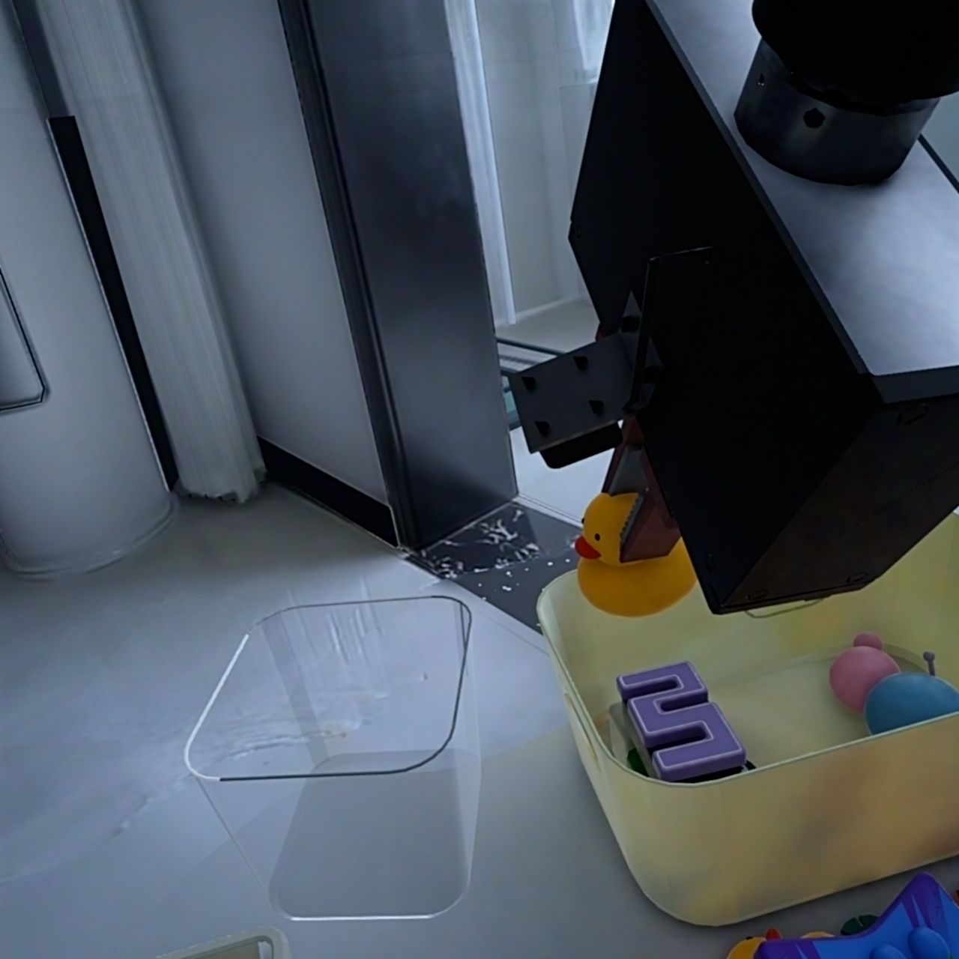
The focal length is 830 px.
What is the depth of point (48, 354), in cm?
161.7
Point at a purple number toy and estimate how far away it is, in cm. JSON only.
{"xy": [652, 709], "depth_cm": 39.8}
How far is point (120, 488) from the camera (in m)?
1.784
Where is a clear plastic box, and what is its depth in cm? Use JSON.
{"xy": [317, 793], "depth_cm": 34.5}
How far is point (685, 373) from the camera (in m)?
0.202
